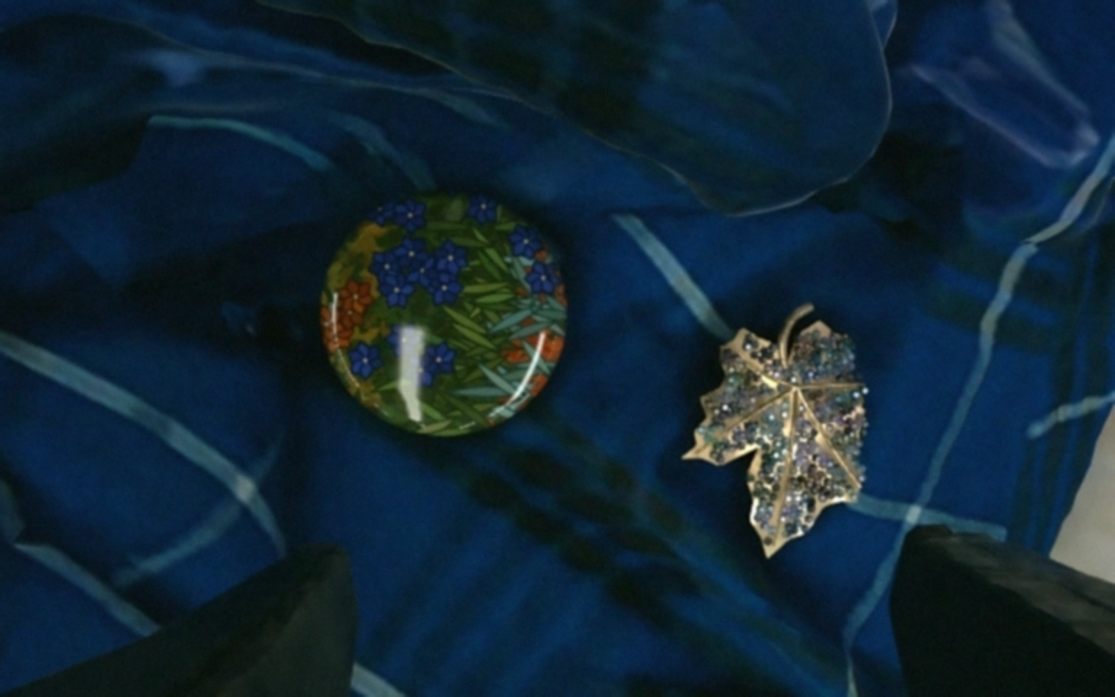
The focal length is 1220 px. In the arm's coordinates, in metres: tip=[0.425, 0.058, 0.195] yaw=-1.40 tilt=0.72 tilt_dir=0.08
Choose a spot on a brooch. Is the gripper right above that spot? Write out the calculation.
Brooch: at (793, 465)
Where the gripper would land: (558, 423)
Gap right in the image ≈ 0.042 m
Gap up in the image ≈ -0.008 m
Image right, in the arm's axes = (cos(yaw), sin(yaw)) = (cos(-1.40), sin(-1.40)) = (0.170, -0.985)
Image up, in the arm's axes = (-sin(yaw), cos(yaw)) = (0.985, 0.170)
Move = gap right × image right + gap up × image up = 0.042 × (0.170, -0.985) + (-0.008) × (0.985, 0.170) = (-0.001, -0.043) m
New position = tip + move = (0.425, 0.058) + (-0.001, -0.043) = (0.424, 0.015) m
Distance to move = √((-0.001)² + (-0.043)²) = 0.043 m
Lined up (within 0.02 m)? 0.043 ≥ 0.02, so no
